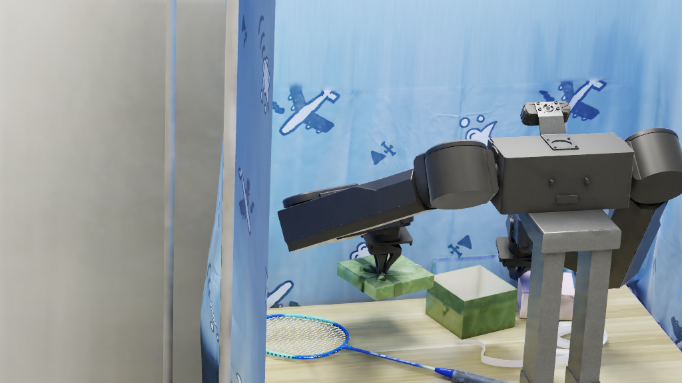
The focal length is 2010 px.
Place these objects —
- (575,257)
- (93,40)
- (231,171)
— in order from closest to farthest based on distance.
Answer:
(231,171) < (575,257) < (93,40)

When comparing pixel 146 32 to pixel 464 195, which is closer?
pixel 464 195

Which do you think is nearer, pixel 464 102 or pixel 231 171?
pixel 231 171

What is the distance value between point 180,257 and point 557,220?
1263mm

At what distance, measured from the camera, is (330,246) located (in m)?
4.559

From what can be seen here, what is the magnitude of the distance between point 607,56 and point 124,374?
1.394 metres

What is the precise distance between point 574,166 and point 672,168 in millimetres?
197

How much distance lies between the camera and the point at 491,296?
4465 mm

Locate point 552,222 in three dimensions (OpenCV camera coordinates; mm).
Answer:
(400, 59, 3804)

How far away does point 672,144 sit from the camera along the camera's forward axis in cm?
390.2

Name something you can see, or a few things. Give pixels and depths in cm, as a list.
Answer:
- green gift box lid (379, 286): 430.6 cm
- blue badminton racket (471, 379): 425.1 cm
- long white strip (501, 362): 434.7 cm

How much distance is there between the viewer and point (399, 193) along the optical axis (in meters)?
3.866

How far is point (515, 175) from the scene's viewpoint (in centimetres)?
380.3

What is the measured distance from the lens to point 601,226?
12.452 ft

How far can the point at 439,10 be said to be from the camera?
173.50 inches

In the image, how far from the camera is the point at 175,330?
191.42 inches

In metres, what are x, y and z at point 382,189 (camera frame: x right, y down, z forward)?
(0.080, -0.003, 3.886)

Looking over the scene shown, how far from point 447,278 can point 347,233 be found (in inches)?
26.23
